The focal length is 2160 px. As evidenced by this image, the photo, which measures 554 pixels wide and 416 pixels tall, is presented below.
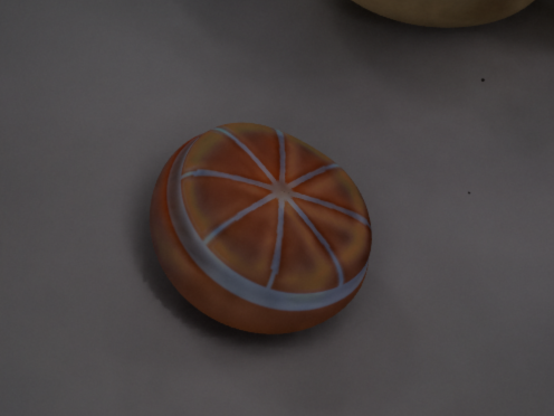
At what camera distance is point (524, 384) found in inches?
23.59

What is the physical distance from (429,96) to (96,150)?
0.108 metres

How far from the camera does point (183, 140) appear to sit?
2.022 feet

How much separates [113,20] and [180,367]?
11.7 centimetres

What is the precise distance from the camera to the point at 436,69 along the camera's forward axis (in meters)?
0.658

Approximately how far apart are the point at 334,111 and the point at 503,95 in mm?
57

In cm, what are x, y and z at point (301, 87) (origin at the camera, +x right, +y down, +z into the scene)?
(0.7, -3.5, 63.9)

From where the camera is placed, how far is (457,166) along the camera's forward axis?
2.094 ft

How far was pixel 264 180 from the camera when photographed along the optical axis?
1.855 feet

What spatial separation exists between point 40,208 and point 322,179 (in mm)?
78

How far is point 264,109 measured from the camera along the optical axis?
63.1 cm

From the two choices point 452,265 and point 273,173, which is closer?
point 273,173

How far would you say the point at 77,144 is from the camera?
60.5 centimetres

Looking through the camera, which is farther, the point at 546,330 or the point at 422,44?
the point at 422,44

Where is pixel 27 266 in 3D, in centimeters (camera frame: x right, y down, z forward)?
(-6.7, 1.6, 57.8)

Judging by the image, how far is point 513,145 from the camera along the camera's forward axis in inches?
25.53
